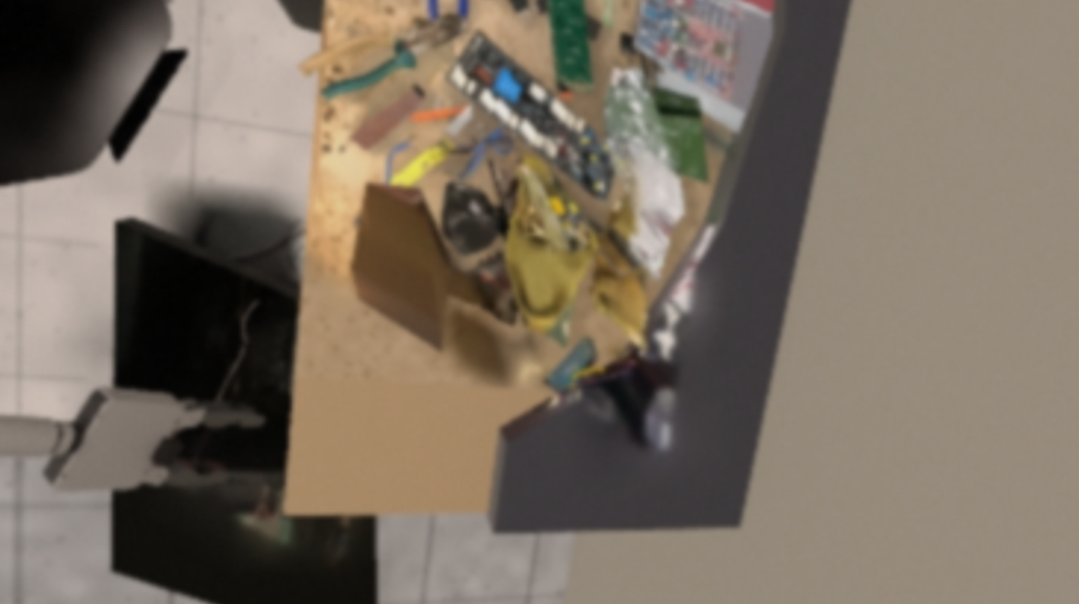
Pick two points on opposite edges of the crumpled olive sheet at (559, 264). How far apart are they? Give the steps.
Physical size ≈ 19.0 cm
Edge pixels: (504, 261), (642, 270)
Size in pixels = √((642 - 504)² + (270 - 261)²) = 138 px
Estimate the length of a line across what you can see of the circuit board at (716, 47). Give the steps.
Physical size ≈ 20.1 cm
Edge pixels: (636, 13), (763, 67)
Size in pixels = √((763 - 636)² + (67 - 13)²) = 138 px
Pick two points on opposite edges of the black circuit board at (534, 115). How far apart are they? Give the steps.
Physical size ≈ 26.1 cm
Edge pixels: (460, 53), (612, 180)
Size in pixels = √((612 - 460)² + (180 - 53)²) = 198 px
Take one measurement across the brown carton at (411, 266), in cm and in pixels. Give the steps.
Physical size ≈ 11.9 cm
Edge pixels: (350, 260), (447, 270)
Size in pixels = √((447 - 350)² + (270 - 260)²) = 98 px
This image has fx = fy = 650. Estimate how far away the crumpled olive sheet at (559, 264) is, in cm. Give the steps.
Depth = focal length × physical size / size in pixels = 650 × 19.0 / 138 = 89.5 cm
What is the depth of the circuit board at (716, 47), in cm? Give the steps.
Depth = focal length × physical size / size in pixels = 650 × 20.1 / 138 = 94.7 cm
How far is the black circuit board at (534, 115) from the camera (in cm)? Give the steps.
Depth = focal length × physical size / size in pixels = 650 × 26.1 / 198 = 85.7 cm
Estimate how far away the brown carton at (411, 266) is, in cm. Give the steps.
Depth = focal length × physical size / size in pixels = 650 × 11.9 / 98 = 78.9 cm
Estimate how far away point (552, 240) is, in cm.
84.3
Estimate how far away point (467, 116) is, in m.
0.838
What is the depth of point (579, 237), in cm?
86.8
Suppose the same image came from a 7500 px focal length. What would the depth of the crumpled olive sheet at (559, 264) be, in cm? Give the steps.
Depth = focal length × physical size / size in pixels = 7500 × 19.0 / 138 = 1032.6 cm
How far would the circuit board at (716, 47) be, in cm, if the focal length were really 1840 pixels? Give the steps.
Depth = focal length × physical size / size in pixels = 1840 × 20.1 / 138 = 268.0 cm
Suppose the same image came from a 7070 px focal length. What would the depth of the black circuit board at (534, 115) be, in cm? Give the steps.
Depth = focal length × physical size / size in pixels = 7070 × 26.1 / 198 = 932.0 cm
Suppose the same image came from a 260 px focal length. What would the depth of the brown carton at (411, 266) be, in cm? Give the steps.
Depth = focal length × physical size / size in pixels = 260 × 11.9 / 98 = 31.6 cm
